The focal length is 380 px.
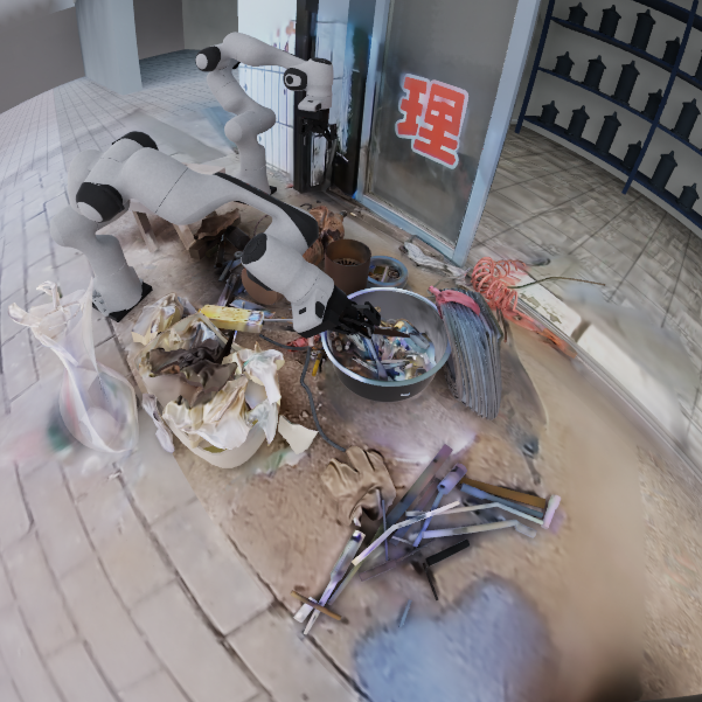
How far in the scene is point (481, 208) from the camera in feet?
3.919

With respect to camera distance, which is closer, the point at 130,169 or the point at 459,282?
the point at 130,169

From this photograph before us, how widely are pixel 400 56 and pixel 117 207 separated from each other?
1161 millimetres

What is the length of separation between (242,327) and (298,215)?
15.92 inches

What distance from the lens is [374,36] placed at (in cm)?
107.6

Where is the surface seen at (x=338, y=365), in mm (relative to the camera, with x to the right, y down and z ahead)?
(-29, 32, 846)

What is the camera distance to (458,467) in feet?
2.651

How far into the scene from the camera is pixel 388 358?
942mm

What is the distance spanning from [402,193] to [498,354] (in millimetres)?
941

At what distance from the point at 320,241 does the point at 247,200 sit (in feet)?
1.599

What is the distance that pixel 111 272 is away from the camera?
37.44 inches

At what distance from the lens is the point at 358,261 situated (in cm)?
109.9

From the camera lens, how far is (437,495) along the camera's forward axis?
0.778 m

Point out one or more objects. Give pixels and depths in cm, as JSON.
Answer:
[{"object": "yellow power strip", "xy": [236, 317], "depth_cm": 100.8}, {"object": "clear plastic bag", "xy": [105, 403], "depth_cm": 72.1}, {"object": "long flat bar", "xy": [433, 470], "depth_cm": 82.5}, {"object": "brown flat bar", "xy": [541, 505], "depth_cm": 77.7}]

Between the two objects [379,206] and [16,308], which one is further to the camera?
[379,206]

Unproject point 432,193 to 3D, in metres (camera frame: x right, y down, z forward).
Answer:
(0.322, -0.623, 1.370)

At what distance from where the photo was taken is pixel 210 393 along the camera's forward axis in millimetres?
744
